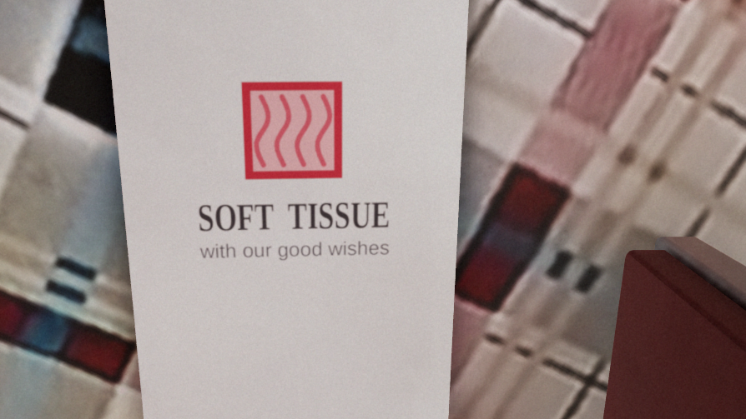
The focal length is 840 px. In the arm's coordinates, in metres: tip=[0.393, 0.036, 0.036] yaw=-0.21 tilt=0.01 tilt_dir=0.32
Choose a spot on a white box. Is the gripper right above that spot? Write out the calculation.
White box: pixel (343, 317)
Where the gripper would land: (296, 262)
Error right in the image ≈ 0.006 m
Error up in the image ≈ -0.008 m
Image right, in the arm's axes = (cos(yaw), sin(yaw)) = (cos(-0.21), sin(-0.21)) = (0.978, -0.208)
Image up, in the arm's axes = (-sin(yaw), cos(yaw)) = (0.208, 0.978)
Move = error right × image right + error up × image up = 0.006 × (0.978, -0.208) + (-0.008) × (0.208, 0.978) = (0.004, -0.009) m
Target = tip + move = (0.393, 0.036) + (0.004, -0.009) = (0.397, 0.027) m
Length of the move = √(0.004² + (-0.009)²) = 0.010 m
Lined up (within 0.02 m)? 0.010 < 0.02, so yes
